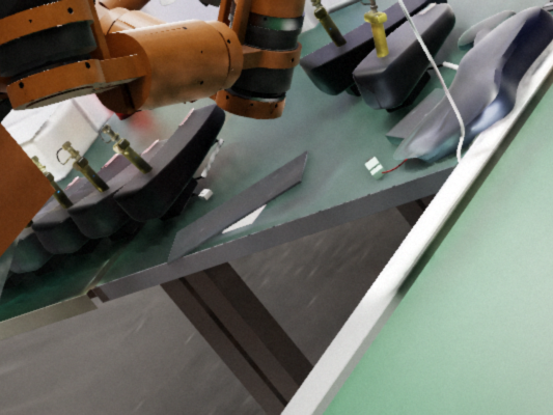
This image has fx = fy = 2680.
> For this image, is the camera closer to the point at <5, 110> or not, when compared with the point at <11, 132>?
yes
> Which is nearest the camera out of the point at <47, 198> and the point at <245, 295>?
the point at <47, 198>
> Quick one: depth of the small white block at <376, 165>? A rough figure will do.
3.0 m
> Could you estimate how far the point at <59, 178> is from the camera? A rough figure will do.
3.8 m
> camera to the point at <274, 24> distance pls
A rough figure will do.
2.8 m
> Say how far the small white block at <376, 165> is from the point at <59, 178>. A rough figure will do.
0.9 m
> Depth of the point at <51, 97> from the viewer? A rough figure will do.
2.5 m
